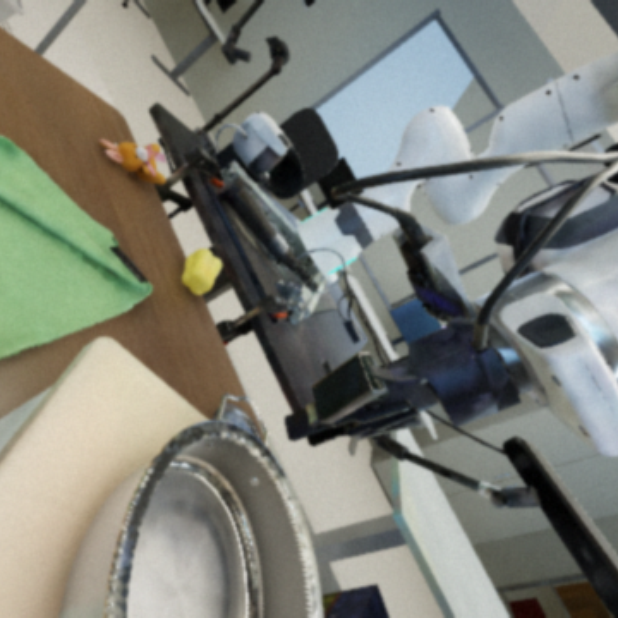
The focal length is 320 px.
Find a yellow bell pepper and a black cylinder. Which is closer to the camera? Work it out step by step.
Yellow bell pepper: at (208, 270), depth ≈ 42.3 cm
Black cylinder: at (256, 224), depth ≈ 57.0 cm
Compare the depths: 42.3 < 57.0
Closer: yellow bell pepper
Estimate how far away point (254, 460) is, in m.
0.143
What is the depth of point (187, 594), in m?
0.115
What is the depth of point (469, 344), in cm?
22.5
